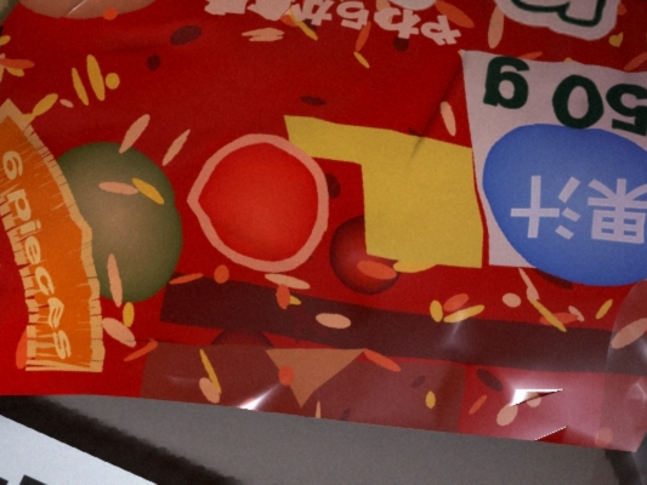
depth reading for pixel x=293, y=471: 433 millimeters.
estimated depth of pixel x=86, y=380: 381 millimeters.
spatial distance pixel x=505, y=40 to pixel x=86, y=380: 103 millimeters.
